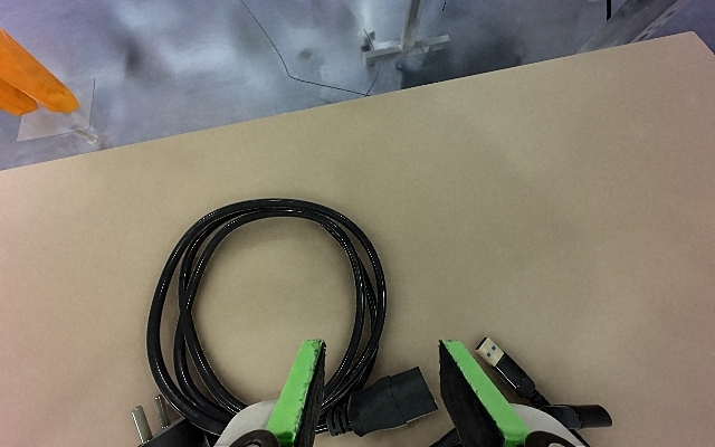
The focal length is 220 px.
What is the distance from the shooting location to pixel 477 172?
0.608ft

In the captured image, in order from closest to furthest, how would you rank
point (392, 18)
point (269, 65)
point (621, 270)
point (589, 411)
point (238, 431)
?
point (238, 431)
point (589, 411)
point (621, 270)
point (269, 65)
point (392, 18)

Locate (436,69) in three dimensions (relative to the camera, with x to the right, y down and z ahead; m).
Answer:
(0.479, -0.934, 1.320)

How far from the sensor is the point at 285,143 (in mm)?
193

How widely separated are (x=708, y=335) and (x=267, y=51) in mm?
1867

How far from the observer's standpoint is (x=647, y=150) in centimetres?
19.1

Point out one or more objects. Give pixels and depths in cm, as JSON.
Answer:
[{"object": "black coiled cable", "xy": [380, 411], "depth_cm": 12.3}]

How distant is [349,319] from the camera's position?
0.507 ft

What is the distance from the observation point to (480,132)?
196mm

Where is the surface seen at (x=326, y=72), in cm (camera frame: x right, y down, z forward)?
(-18.7, -92.2, 132.3)

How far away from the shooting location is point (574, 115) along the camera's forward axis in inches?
7.91

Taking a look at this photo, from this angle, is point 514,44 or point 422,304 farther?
point 514,44

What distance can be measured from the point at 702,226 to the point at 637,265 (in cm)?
6.9

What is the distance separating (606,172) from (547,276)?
4.36 inches

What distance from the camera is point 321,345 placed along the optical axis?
8.4cm

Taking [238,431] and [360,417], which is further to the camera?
[360,417]

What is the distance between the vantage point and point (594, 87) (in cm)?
20.9

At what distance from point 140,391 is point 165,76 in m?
1.86
